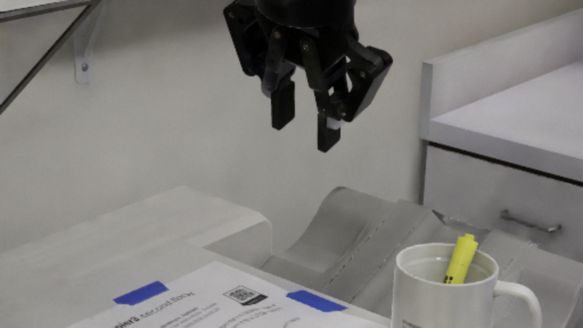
Prompt: Compute the depth of the spot at <512, 100> in camera coordinates. Use meters. Leave out the unit.
Response: 2.48

Prompt: I'd like to know which is nearer the camera: the spot at <528, 100> or the spot at <231, 78>.
Response: spot at <231, 78>

Prompt: Between the spot at <259, 216> and the spot at <541, 25>, what's closest to the camera?
Response: spot at <259, 216>

Prompt: Say which is more distant from the camera: the spot at <363, 17> or the spot at <178, 120>.
Response: spot at <363, 17>

